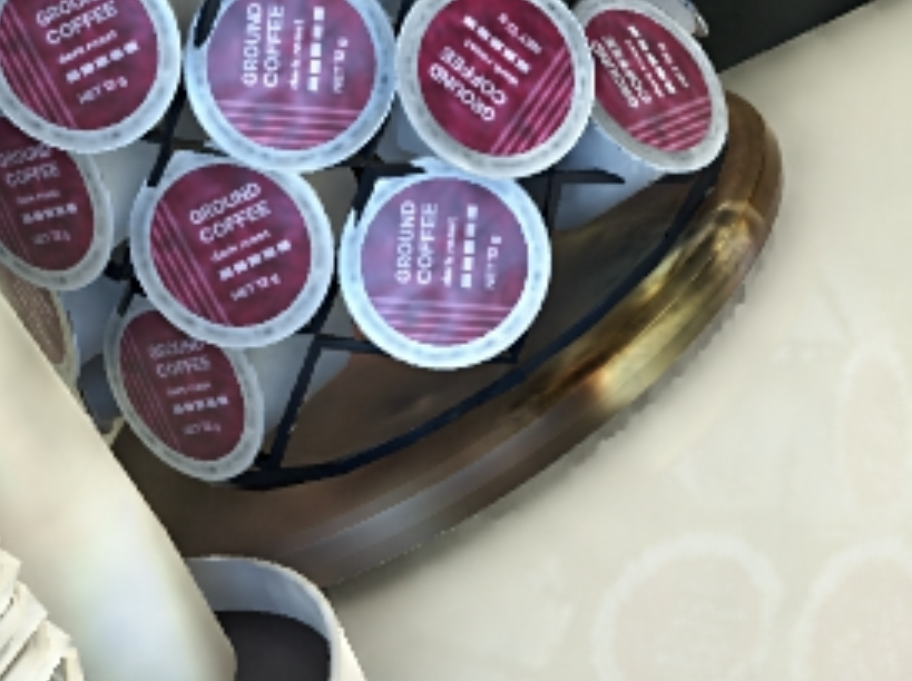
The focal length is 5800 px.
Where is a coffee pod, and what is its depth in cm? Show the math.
Pixel: (489, 71)
Edges: (394, 56), (594, 95)
Span in the image = √((594 − 394)² + (95 − 56)²) = 204 px
Real span ≈ 5.1 cm
Depth = focal length × real span ÷ span in the image = 5800 × 5.1 ÷ 204 = 145.0 cm
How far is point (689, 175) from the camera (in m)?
1.424
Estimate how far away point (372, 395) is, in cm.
143.8
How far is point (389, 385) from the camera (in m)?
1.438
